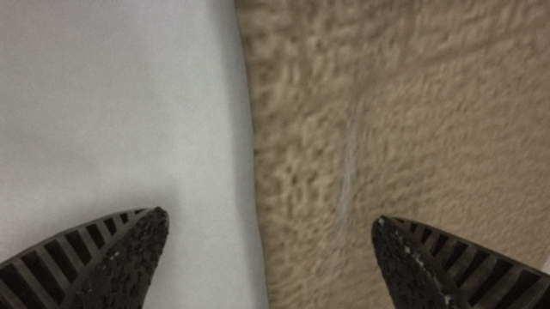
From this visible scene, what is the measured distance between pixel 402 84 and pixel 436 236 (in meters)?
0.049

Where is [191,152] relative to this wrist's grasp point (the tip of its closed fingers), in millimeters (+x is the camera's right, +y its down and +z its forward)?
(-18, -9, 7)

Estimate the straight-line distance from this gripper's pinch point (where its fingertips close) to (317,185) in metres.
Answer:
0.025

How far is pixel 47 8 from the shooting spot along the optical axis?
0.075 m

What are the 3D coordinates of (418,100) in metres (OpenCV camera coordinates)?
(0.038, -0.014, 0.122)

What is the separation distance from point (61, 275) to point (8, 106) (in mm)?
34

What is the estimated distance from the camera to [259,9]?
3.35 inches

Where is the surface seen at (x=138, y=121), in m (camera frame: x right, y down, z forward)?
(-0.028, -0.007, 0.093)

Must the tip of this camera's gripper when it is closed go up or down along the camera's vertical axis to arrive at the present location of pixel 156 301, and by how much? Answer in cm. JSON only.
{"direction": "down", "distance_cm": 3.2}

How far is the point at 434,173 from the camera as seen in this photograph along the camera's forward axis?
143 millimetres

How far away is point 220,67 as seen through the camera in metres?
0.095

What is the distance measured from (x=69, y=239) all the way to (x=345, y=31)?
0.220 ft

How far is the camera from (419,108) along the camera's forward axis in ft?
0.405

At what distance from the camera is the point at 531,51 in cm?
13.1

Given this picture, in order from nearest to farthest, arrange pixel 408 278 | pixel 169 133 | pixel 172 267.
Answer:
pixel 408 278 → pixel 169 133 → pixel 172 267

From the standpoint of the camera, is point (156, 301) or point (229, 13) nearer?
point (229, 13)

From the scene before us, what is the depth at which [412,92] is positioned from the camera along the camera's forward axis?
119 mm

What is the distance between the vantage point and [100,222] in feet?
0.262

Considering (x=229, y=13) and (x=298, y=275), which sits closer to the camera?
(x=229, y=13)

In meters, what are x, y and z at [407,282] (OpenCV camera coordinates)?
(0.023, 0.022, 0.079)

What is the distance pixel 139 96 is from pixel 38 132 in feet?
0.064

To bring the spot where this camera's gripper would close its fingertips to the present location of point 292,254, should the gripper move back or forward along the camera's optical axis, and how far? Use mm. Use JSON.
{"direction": "forward", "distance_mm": 35}

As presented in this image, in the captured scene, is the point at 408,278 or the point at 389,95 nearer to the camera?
the point at 408,278

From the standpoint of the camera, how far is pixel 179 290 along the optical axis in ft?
0.418

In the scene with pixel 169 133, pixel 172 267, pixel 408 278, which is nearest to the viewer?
pixel 408 278

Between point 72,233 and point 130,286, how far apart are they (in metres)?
0.013

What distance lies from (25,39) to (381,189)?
0.099 metres
